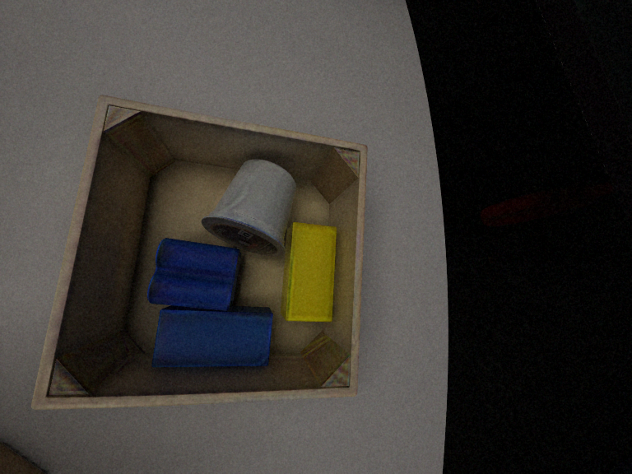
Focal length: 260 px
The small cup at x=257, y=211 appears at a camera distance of 5 in.
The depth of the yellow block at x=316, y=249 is 6 in.
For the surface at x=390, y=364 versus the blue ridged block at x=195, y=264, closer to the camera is the blue ridged block at x=195, y=264.
